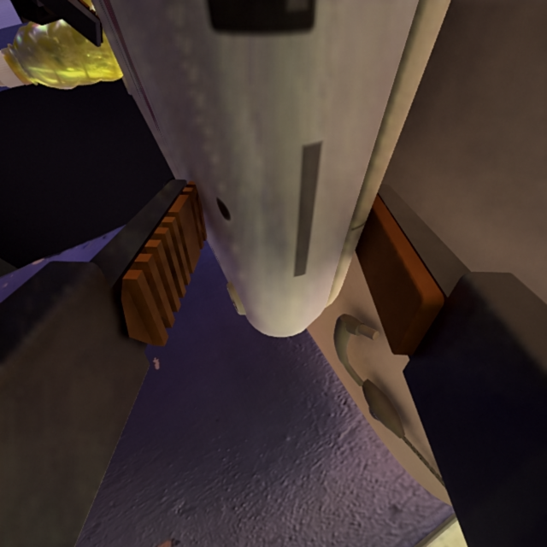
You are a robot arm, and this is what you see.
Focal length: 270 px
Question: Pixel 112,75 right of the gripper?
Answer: no

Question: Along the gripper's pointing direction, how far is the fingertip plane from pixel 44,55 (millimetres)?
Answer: 314 millimeters

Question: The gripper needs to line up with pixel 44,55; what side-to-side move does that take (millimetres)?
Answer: 263 millimeters left

